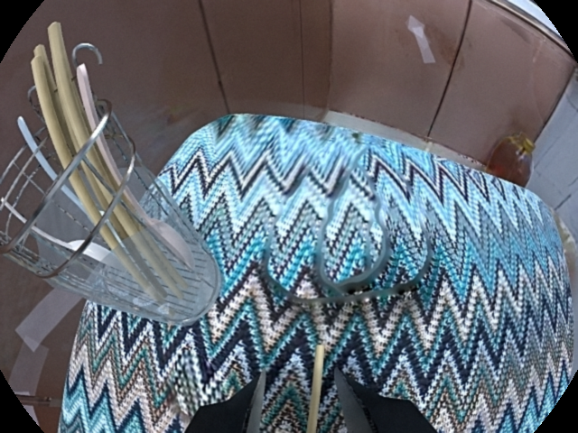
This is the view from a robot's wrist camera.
Give me the range from the camera to the utensil holder at 142,283. (Unit: meters) Digits only.

0.087

Give me the range from the camera to the chopstick at 315,382. (Unit: meters) Digits only.

0.124

Give me the range from the camera to the pink spoon at 83,79. (Unit: meters) Digits only.

0.048

Give me the range from the camera to the surface at 60,148. (Unit: meters) Digits only.

0.069

Give me the range from the camera to the surface at 81,115. (Unit: meters) Digits only.

0.066

Give me the range from the camera to the surface at 53,134. (Unit: meters) Digits only.

0.063

Distance, the pink spoon at 83,79 to the utensil holder at 142,283? (Unit: meters) Digits only.

0.092

